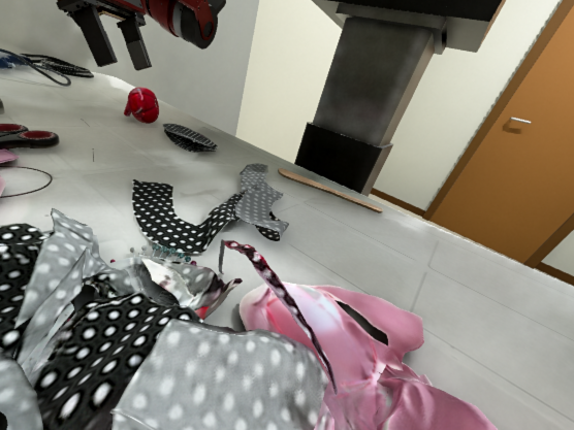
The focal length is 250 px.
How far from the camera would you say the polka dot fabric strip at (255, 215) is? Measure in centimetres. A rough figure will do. It's roughly 22 centimeters from the lens.
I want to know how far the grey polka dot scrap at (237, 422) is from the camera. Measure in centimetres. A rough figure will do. The camera is 8 centimeters from the grey polka dot scrap at (237, 422).
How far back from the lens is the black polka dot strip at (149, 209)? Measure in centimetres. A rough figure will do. Looks like 20 centimeters.
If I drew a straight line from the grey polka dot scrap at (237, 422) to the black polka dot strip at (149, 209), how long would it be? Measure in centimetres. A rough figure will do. Looks like 17 centimeters.
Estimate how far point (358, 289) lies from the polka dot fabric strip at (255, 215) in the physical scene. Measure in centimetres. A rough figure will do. About 10 centimeters.
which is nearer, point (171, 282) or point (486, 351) Point (171, 282).
